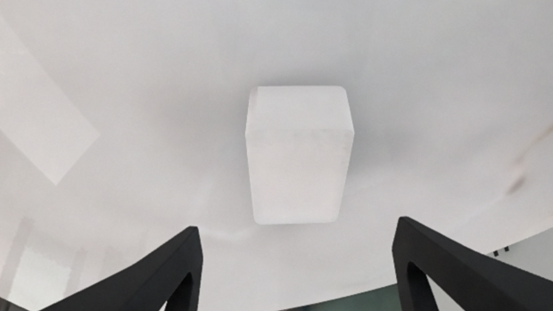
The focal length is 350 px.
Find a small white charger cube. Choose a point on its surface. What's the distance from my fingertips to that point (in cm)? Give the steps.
Where the fingertips would meet: at (298, 239), depth ≈ 10.6 cm
Small white charger cube: at (318, 136), depth ≈ 10.1 cm
Ahead = object depth − fingertip depth = 10.1 − 10.6 = -0.5 cm
Right of the fingertips ≈ 0.6 cm
Down from the fingertips ≈ -3.1 cm
Distance = √(ahead² + right² + down²) = √((-0.5)² + 0.6² + (-3.1)²) = 3.2 cm
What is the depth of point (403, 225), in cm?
9.7
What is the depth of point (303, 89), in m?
0.112
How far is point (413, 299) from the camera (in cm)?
8.7
